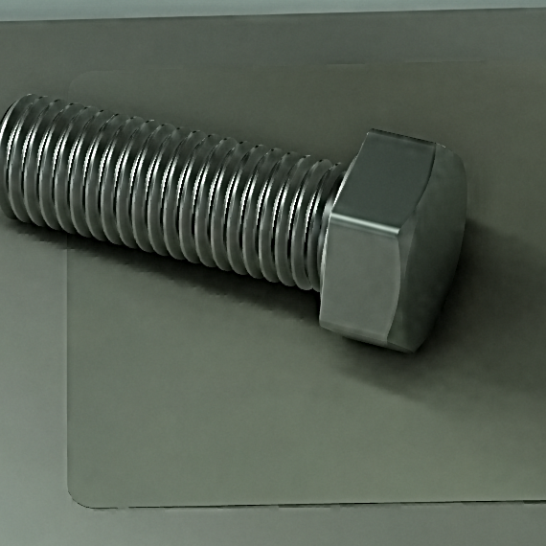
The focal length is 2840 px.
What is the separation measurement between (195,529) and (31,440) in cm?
2.8

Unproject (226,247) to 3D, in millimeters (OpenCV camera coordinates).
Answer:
(-7, -4, 410)

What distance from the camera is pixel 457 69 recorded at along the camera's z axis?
0.446m

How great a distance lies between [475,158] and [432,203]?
0.121ft

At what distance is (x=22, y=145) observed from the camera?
420 mm

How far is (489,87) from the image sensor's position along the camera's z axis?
1.456 feet

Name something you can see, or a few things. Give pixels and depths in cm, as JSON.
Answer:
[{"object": "large steel bolt", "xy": [88, 186], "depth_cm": 41.5}]

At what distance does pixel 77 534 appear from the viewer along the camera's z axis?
399 millimetres

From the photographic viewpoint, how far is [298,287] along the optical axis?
42.3cm

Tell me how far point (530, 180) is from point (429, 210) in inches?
1.48

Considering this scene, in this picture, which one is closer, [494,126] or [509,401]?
[509,401]

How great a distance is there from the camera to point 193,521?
400mm

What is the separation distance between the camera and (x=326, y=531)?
1.309 ft

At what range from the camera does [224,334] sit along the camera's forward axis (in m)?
0.418

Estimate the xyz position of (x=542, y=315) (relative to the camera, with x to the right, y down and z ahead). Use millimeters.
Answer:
(40, 6, 419)

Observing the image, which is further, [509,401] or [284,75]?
[284,75]
